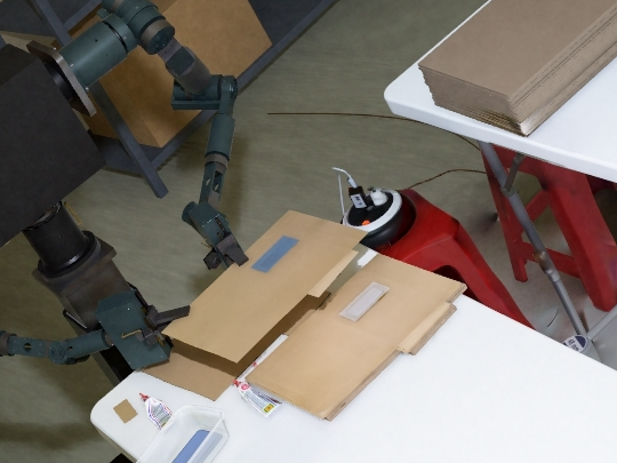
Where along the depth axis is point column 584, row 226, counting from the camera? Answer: 4.03 m or so.
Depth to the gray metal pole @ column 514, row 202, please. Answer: The gray metal pole @ column 514, row 202 sits about 3.78 m away.
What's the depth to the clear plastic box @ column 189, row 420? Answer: Its depth is about 3.14 m.
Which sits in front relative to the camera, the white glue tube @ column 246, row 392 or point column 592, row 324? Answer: The white glue tube @ column 246, row 392, by the look of it.
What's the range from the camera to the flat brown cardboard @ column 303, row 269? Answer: The depth is 3.21 m.
